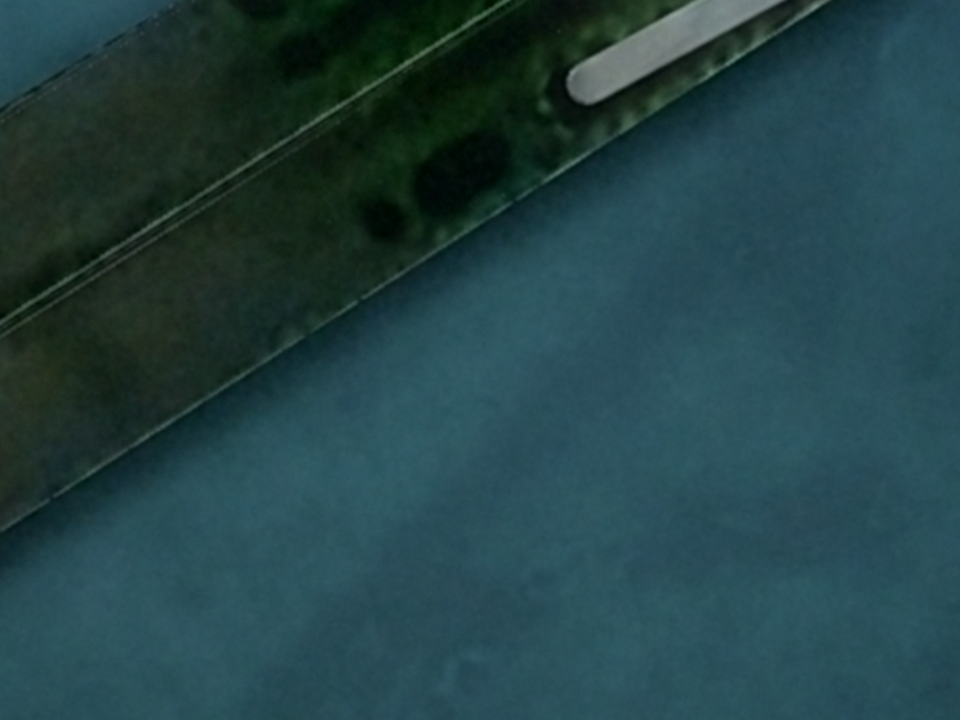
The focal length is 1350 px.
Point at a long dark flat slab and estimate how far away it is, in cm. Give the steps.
Position in the image: (252, 221)
Edge pixels: (87, 55), (273, 356)
Apparent size = √((273 − 87)² + (356 − 55)²) = 354 px
Real size ≈ 6.0 cm
Distance from the camera = focal length × real size / apparent size = 1350 × 6.0 / 354 = 22.9 cm
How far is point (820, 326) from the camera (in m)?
0.253
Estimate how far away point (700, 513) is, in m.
0.256
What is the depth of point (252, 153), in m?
0.231
